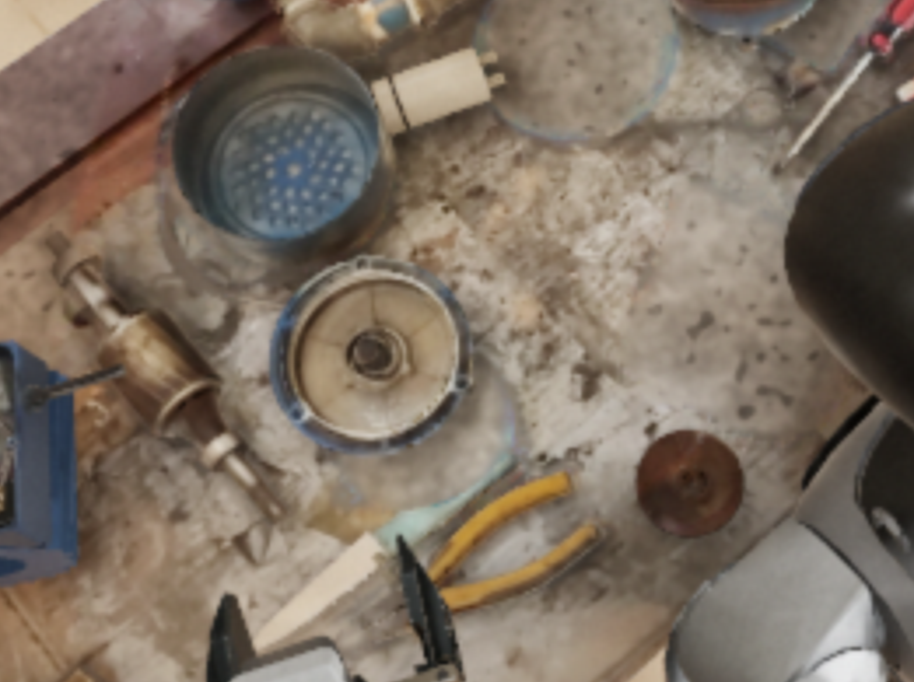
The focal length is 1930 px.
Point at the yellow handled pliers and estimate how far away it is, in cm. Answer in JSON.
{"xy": [474, 599], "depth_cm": 104.1}
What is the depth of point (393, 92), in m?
1.14
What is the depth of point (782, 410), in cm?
107.8
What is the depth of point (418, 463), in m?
1.09
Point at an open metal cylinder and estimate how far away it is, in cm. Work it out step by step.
Location: (306, 187)
Edge pixels: (205, 73), (363, 231)
Span in the image = √((363 − 205)² + (231 − 73)²) = 223 px
Real span ≈ 13.3 cm
Distance from the camera = focal length × real span ÷ span in the image = 1930 × 13.3 ÷ 223 = 115.1 cm
